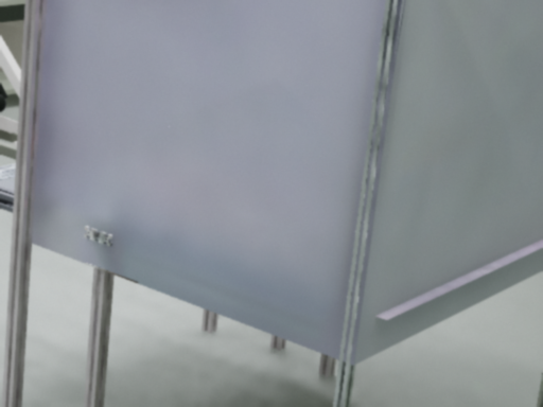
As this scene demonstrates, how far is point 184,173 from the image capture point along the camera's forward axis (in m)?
3.68

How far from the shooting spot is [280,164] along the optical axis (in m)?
3.50

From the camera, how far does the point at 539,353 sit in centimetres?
546.4

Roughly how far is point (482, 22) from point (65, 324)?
223.1cm

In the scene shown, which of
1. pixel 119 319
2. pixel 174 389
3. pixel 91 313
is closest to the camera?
pixel 91 313

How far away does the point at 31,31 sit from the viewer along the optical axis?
3831 millimetres

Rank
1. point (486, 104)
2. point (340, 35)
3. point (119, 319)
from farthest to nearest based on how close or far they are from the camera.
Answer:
1. point (119, 319)
2. point (486, 104)
3. point (340, 35)

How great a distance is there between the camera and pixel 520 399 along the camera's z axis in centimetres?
505.1

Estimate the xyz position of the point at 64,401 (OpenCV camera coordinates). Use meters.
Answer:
(-0.642, 0.612, 4.654)

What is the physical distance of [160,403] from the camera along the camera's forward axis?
471.5 cm

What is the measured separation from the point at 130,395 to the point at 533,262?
1.36 metres

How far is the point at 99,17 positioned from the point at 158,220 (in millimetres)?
531

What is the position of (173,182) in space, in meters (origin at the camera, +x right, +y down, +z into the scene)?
(-0.242, -0.051, 3.710)

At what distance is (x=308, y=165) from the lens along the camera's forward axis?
11.336 ft

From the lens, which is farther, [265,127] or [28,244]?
[28,244]

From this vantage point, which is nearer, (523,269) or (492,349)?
(523,269)

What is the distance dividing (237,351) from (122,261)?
1393mm

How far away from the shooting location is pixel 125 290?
5.62m

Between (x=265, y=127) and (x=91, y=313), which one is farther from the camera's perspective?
(x=91, y=313)

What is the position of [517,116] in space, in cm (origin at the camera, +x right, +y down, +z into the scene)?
(63.3, -22.6, 387.8)

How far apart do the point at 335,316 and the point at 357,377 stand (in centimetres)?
162.2

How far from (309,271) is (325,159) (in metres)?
0.27

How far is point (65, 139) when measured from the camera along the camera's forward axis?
12.810ft
